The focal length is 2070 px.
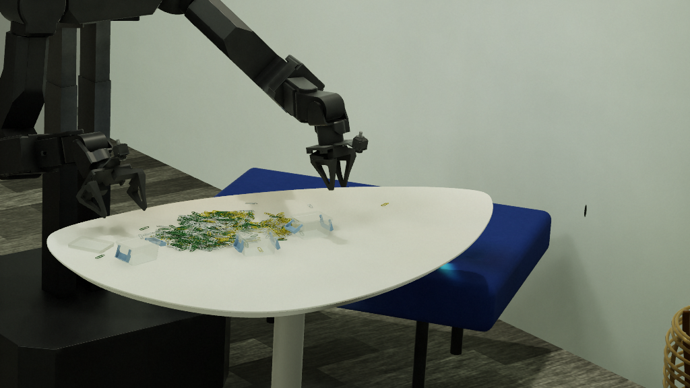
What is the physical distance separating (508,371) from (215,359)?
82.0 centimetres

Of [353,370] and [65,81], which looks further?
[353,370]

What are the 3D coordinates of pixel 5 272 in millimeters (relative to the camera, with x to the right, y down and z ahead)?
(-855, 197, 5210)

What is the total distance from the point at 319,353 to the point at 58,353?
0.91 m

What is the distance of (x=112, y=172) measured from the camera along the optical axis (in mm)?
4459

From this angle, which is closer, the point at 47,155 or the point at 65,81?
the point at 47,155

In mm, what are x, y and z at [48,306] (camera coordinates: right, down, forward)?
(-715, 273, 5006)

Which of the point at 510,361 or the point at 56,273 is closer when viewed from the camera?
the point at 56,273

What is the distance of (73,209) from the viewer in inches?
197.14

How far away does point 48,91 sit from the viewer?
4.94 meters

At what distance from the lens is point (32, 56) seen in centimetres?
466.4

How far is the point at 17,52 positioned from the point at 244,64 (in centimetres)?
54.1

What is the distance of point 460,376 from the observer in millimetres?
5367

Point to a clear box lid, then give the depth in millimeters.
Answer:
[86,246], 4391 millimeters

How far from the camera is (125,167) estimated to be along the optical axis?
4473mm

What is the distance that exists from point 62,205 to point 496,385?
1.21 m

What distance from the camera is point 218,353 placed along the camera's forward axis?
507.8 centimetres

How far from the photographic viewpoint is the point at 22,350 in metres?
4.77
